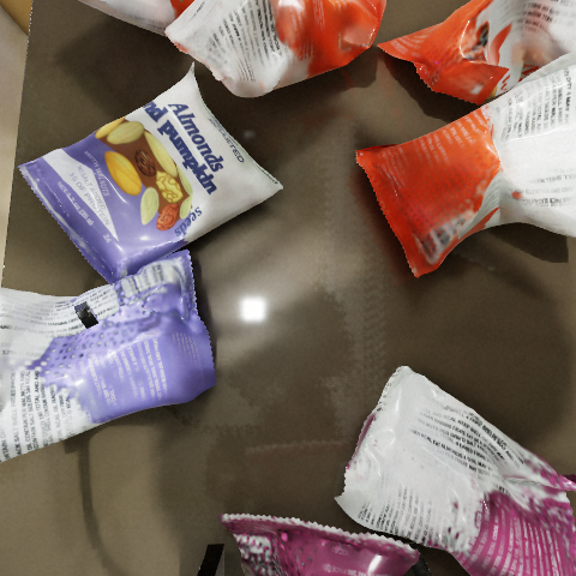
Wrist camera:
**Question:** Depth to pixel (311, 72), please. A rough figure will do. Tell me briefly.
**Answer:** Estimated at 16 cm.

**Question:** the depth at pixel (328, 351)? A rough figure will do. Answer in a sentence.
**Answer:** Pixel (328, 351) sits about 16 cm away.

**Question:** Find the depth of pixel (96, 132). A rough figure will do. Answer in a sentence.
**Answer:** It's roughly 14 cm from the lens.

